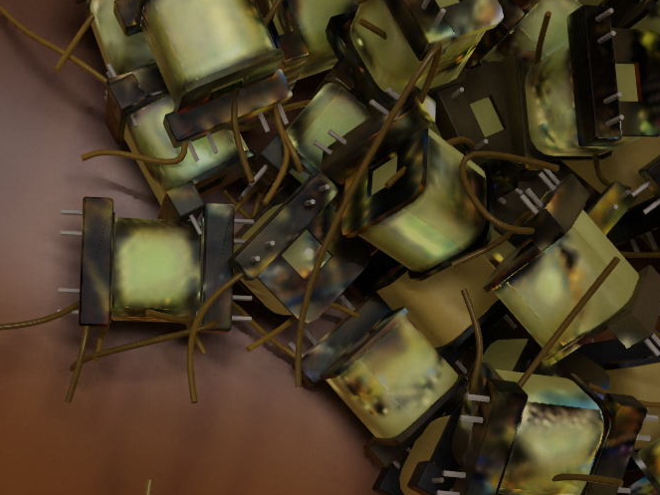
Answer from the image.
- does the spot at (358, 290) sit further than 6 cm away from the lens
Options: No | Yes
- Yes
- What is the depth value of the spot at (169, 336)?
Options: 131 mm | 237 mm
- 131 mm
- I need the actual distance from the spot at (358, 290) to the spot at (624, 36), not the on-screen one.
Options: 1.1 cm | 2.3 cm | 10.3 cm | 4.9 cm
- 4.9 cm
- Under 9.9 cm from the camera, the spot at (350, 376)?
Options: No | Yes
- No
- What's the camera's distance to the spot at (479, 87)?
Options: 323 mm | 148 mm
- 148 mm
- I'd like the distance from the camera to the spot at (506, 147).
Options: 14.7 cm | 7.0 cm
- 14.7 cm
